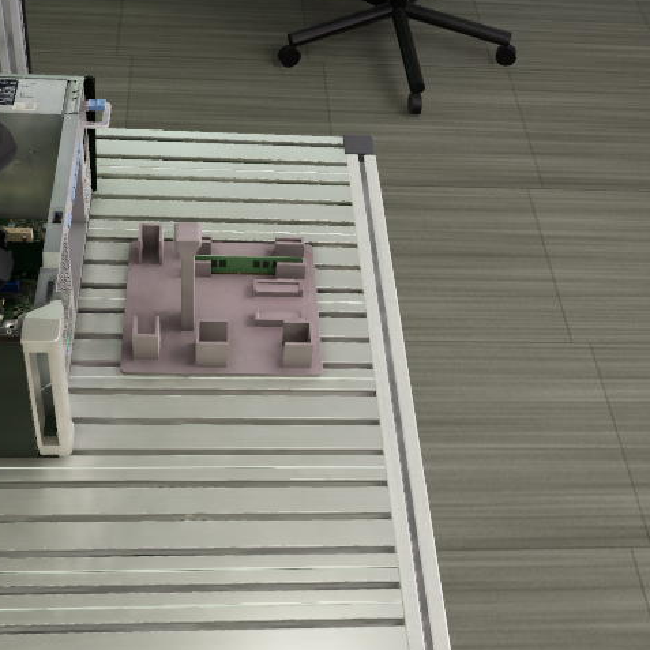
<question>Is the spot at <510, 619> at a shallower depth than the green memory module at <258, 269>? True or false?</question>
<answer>False.</answer>
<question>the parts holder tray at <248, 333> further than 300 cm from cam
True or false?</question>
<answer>False.</answer>
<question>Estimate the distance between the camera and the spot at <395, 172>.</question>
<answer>279 cm.</answer>
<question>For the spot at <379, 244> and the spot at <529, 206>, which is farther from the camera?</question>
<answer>The spot at <529, 206>.</answer>
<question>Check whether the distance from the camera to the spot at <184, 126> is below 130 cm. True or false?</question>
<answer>False.</answer>
